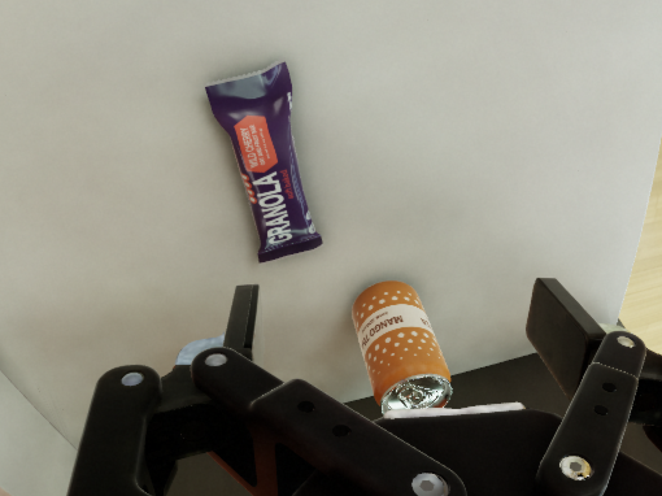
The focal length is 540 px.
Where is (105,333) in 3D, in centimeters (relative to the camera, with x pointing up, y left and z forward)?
(-6.6, 18.6, 41.0)

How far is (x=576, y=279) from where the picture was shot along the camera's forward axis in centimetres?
46.7

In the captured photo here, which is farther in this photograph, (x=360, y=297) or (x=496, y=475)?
(x=360, y=297)

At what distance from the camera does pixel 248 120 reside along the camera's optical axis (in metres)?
0.31

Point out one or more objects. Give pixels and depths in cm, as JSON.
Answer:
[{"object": "purple snack bar", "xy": [258, 147], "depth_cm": 32.1}, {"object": "orange drink can", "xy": [418, 366], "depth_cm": 35.2}]

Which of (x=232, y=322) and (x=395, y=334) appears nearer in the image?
(x=232, y=322)

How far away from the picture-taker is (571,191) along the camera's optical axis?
40.3cm

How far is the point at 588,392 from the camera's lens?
93 millimetres

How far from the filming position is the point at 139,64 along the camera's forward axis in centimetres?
29.2

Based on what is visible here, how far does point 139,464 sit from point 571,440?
0.08 meters

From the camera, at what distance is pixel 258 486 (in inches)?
4.04

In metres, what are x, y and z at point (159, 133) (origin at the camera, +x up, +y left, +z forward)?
(0.075, 0.107, 0.321)

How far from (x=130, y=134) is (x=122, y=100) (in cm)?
2.3

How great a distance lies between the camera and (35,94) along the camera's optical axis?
286 mm

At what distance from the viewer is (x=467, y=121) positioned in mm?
353

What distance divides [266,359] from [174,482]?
16.6 centimetres

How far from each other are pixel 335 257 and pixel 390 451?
327 millimetres

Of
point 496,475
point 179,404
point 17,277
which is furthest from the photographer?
point 17,277
